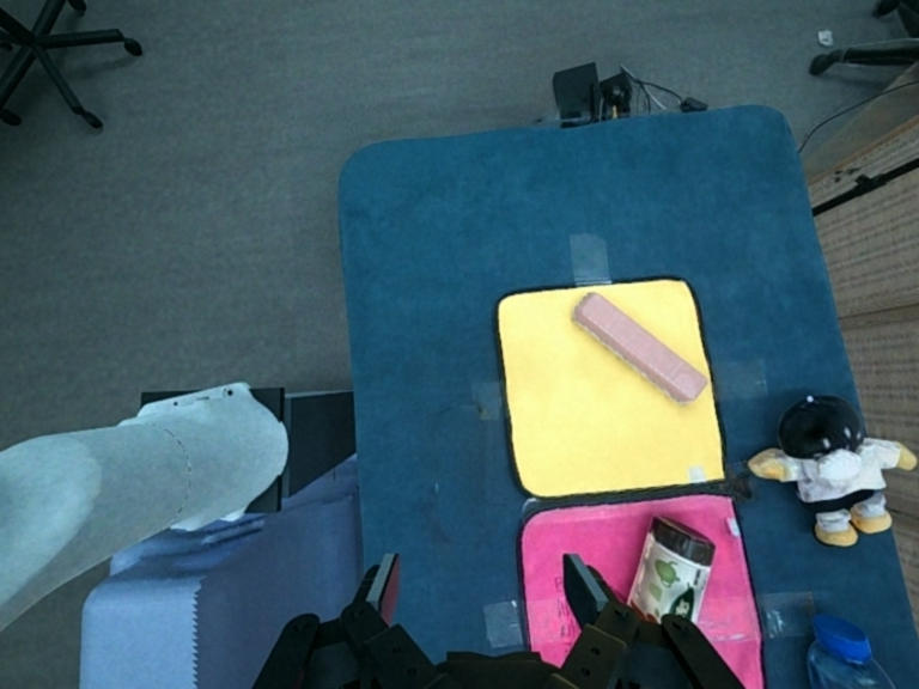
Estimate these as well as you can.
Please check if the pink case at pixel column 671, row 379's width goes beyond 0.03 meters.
Yes.
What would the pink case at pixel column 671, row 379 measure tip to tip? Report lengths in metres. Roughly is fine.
Somewhere around 0.20 meters.
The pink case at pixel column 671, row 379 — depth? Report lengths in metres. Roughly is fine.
0.42 meters, roughly.
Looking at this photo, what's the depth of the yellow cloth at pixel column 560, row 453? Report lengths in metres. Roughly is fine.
Its depth is about 0.43 meters.
